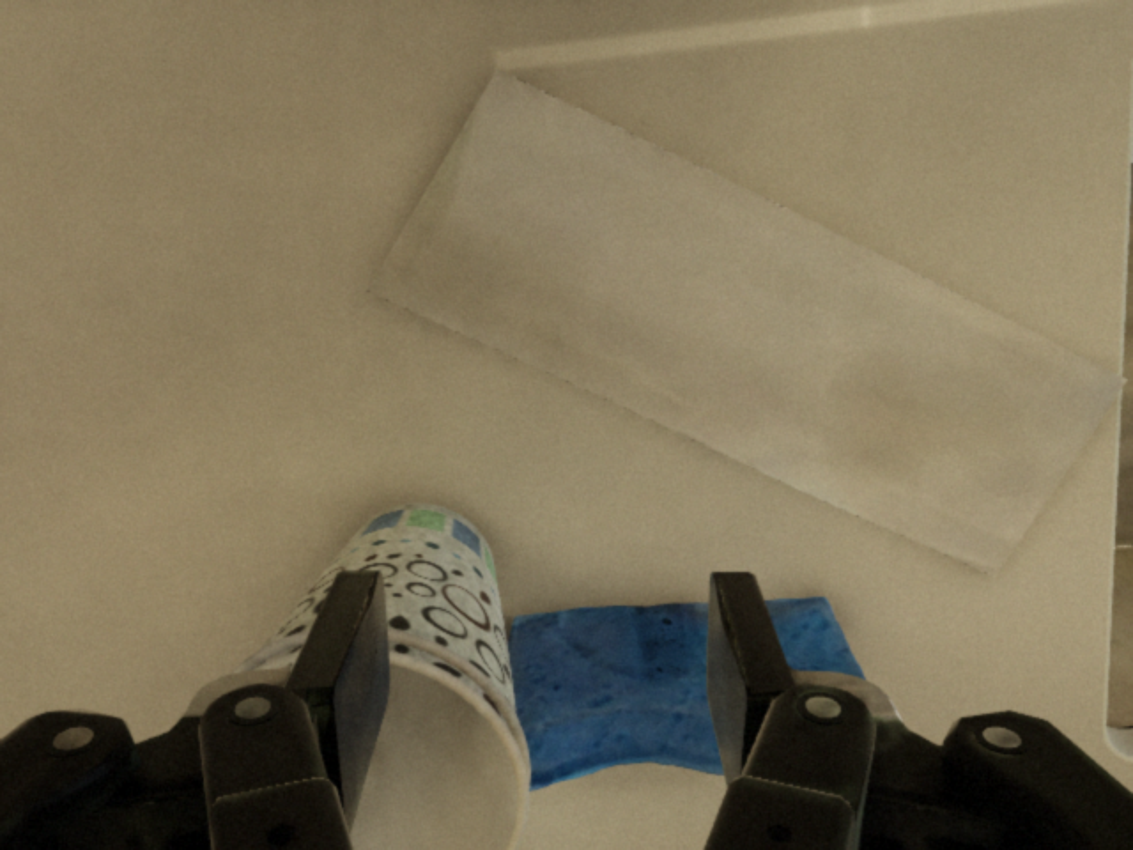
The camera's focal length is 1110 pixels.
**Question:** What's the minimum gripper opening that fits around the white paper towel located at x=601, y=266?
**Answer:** About 8.2 centimetres.

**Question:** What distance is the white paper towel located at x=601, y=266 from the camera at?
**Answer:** About 36.0 centimetres.

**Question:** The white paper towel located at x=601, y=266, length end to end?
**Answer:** About 23.5 centimetres.

